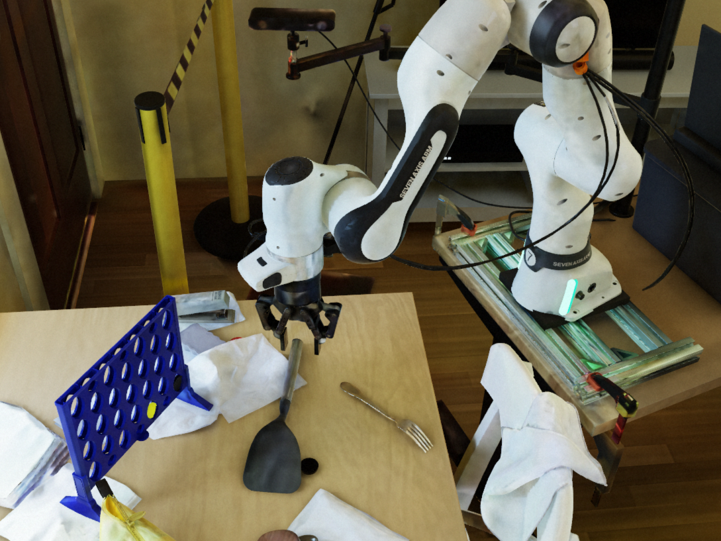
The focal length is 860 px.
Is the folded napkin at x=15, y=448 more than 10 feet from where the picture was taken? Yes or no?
No.

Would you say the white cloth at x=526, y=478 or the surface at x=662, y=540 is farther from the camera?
The surface at x=662, y=540, I'd say.

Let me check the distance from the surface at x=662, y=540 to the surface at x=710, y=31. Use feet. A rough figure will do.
Estimated: 4 feet.

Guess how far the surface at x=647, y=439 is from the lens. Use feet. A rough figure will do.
The depth is 8 feet.

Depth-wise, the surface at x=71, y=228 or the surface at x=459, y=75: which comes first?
That's the surface at x=459, y=75.

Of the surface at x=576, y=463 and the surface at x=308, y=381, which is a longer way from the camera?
It's the surface at x=308, y=381.

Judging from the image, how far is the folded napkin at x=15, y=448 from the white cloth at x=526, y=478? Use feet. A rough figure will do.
Roughly 3 feet in a straight line.

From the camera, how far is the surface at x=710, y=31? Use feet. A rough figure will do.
Looks like 6 feet.

